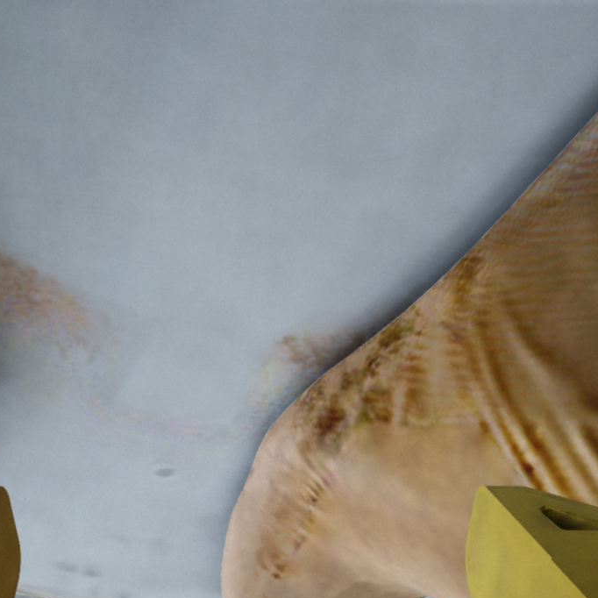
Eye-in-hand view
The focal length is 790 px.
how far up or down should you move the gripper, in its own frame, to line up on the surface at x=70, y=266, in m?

0.010 down

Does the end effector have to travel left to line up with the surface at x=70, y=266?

Yes

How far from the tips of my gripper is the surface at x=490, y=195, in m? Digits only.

0.111

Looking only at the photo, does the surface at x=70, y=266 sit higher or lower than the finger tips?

Higher

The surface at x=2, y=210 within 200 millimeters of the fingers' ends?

Yes

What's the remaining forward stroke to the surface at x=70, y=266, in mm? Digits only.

92

